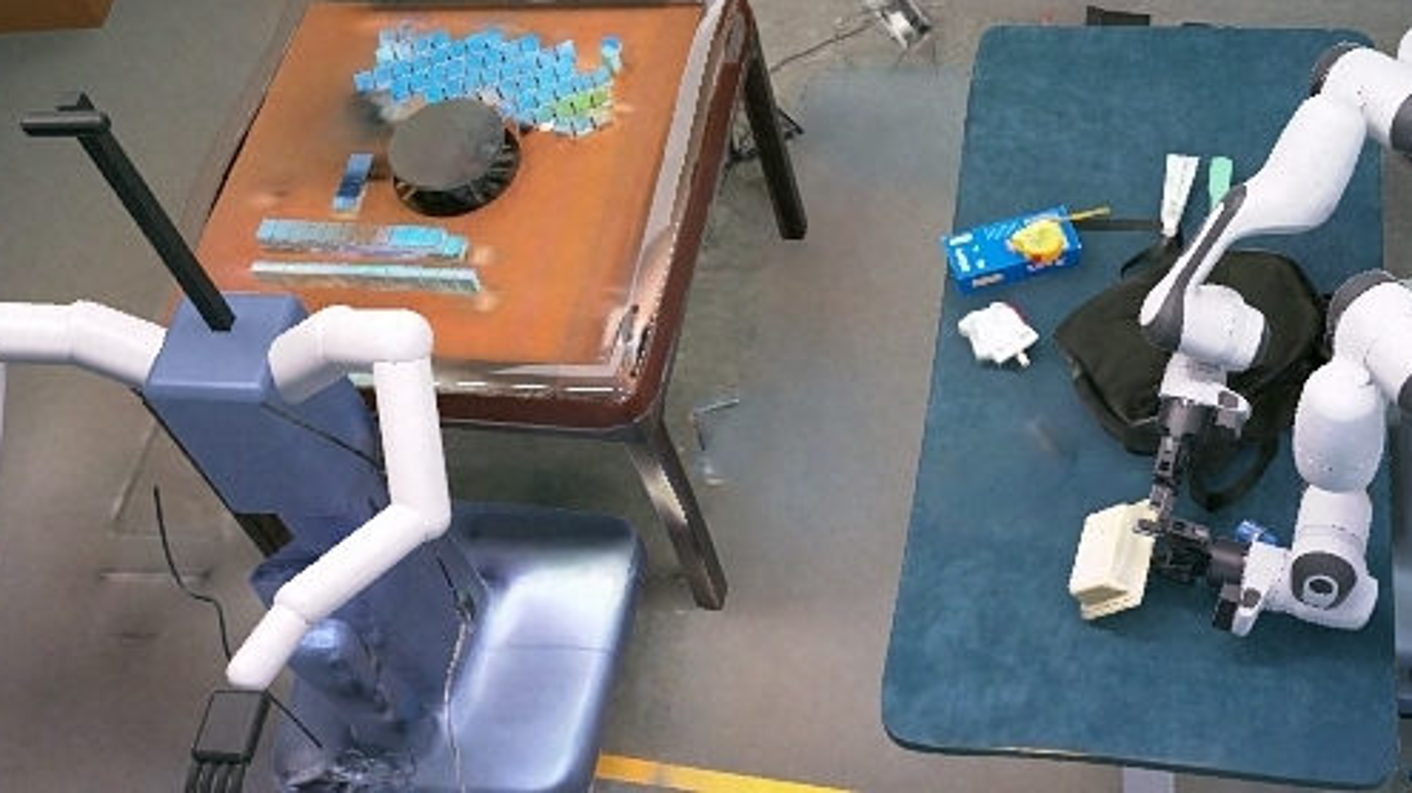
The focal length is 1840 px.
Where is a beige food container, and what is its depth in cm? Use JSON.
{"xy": [1108, 589], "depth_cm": 262.1}
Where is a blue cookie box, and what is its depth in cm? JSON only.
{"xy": [974, 252], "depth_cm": 308.1}
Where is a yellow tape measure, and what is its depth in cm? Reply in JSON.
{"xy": [1048, 238], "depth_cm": 303.4}
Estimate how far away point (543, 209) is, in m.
3.358
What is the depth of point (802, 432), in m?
3.872
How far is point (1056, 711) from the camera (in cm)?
262.1
